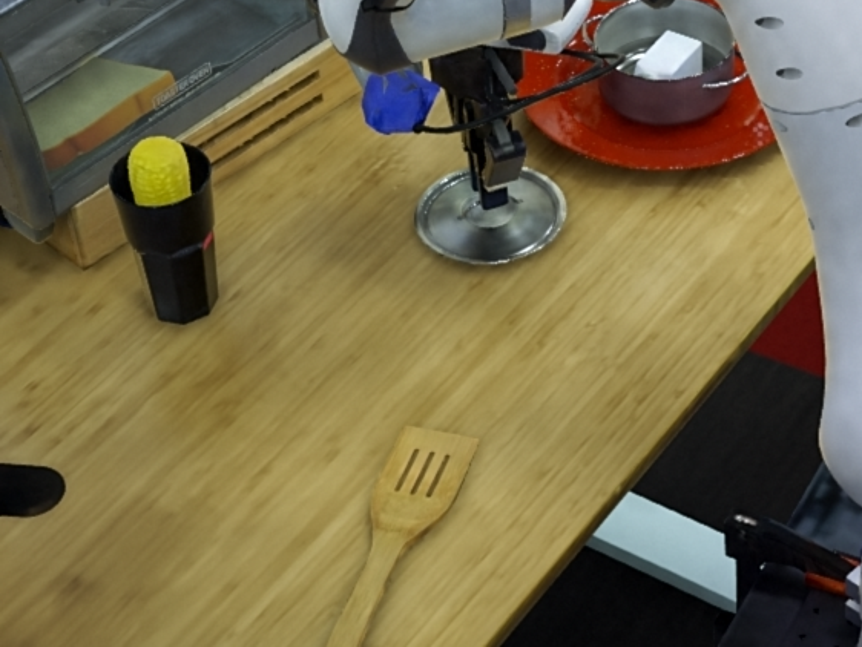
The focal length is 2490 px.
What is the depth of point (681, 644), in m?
2.699
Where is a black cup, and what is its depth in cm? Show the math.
Location: (169, 232)
Endpoints: (128, 243), (214, 226)
Size in pixels = √((214 - 128)² + (243 - 226)²) = 88 px
True size ≈ 6.5 cm
Depth = focal length × true size / size in pixels = 2490 × 6.5 / 88 = 183.9 cm
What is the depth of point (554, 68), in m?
2.112
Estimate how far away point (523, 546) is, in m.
1.724
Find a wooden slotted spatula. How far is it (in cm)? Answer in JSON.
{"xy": [404, 508], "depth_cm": 174.7}
